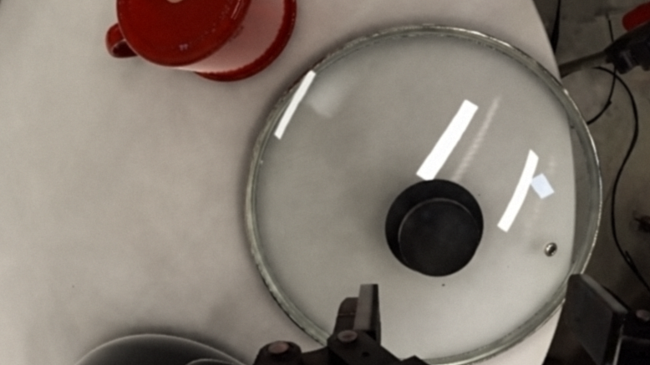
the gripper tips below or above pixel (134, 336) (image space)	above
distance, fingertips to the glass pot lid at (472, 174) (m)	0.099
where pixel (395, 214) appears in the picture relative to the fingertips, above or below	above
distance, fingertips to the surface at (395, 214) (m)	0.092
